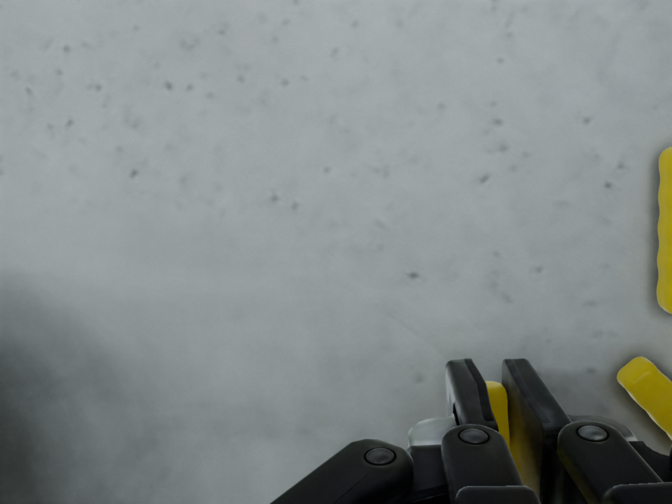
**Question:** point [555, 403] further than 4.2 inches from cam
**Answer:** yes

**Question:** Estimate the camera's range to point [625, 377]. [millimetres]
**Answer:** ~202 millimetres

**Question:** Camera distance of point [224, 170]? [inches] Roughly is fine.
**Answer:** ~8 inches

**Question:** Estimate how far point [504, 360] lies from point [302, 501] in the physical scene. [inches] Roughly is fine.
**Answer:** ~3 inches

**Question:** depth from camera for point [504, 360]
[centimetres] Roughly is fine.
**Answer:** ~16 centimetres

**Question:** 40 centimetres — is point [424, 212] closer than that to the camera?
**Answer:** yes

